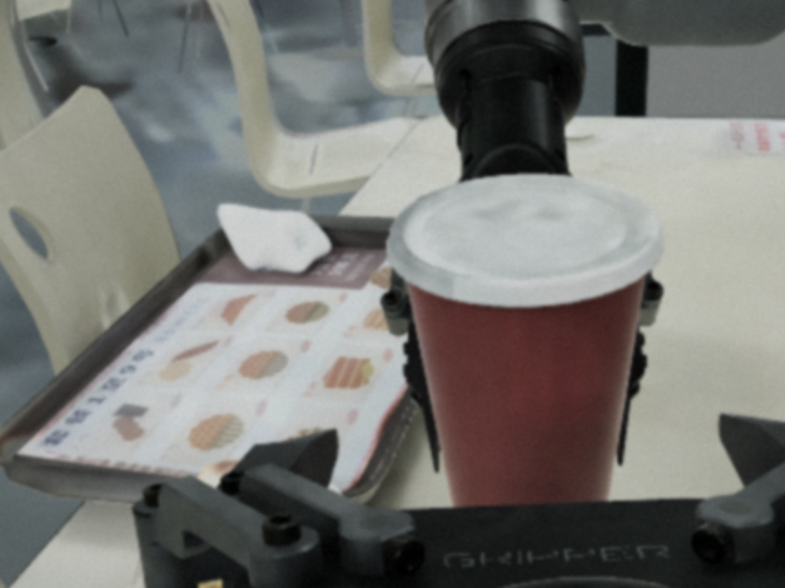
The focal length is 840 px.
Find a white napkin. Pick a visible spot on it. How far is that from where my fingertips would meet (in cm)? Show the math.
Where the fingertips would meet: pixel (525, 414), depth ~ 23.4 cm
White napkin: pixel (244, 224), depth ~ 84.5 cm
Ahead = object depth - fingertip depth = 84.5 - 23.4 = 61.1 cm
Right of the fingertips ~ -25.8 cm
Down from the fingertips ~ -15.1 cm
Straight-line distance = sqrt(ahead**2 + right**2 + down**2) = sqrt(61.1**2 + (-25.8)**2 + (-15.1)**2) = 68.0 cm
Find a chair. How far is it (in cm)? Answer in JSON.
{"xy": [297, 175], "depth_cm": 202.3}
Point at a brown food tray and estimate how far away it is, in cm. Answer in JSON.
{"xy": [19, 472], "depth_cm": 56.2}
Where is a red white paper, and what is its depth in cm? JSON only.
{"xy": [773, 131], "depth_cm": 113.1}
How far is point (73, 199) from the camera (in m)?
0.961
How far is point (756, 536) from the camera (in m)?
0.118
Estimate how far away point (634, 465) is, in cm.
57.9
